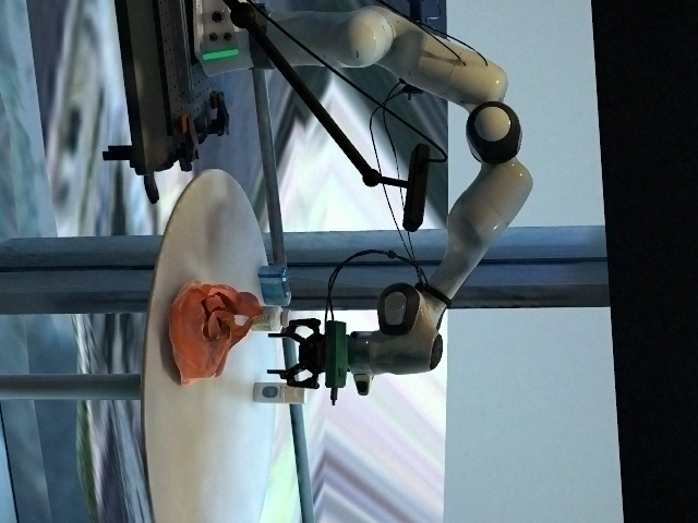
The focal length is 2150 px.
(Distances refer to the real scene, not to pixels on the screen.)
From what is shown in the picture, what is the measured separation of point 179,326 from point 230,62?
1.895ft

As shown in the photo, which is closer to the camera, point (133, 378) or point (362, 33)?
point (362, 33)

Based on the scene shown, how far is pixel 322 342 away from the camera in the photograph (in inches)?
166.47

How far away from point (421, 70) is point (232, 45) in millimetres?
388

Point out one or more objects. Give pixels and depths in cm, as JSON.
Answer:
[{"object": "white container", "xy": [272, 390], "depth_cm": 472.4}]

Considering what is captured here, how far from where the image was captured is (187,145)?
4.330 meters

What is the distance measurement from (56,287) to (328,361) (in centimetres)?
168.2

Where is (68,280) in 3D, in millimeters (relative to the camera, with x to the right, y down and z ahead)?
(-747, 51, 5702)

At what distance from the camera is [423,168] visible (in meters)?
3.927

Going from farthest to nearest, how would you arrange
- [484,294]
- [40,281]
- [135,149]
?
[40,281]
[484,294]
[135,149]

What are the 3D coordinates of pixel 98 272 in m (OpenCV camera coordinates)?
(-0.670, 0.031, 5.739)

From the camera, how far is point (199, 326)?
13.466 ft

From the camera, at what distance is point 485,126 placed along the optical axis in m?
4.163

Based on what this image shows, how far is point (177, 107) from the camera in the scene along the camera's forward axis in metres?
4.326

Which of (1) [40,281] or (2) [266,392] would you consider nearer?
(2) [266,392]

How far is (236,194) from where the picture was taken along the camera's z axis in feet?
15.111

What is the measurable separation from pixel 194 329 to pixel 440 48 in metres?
0.743

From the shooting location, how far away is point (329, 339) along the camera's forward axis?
4.154 m
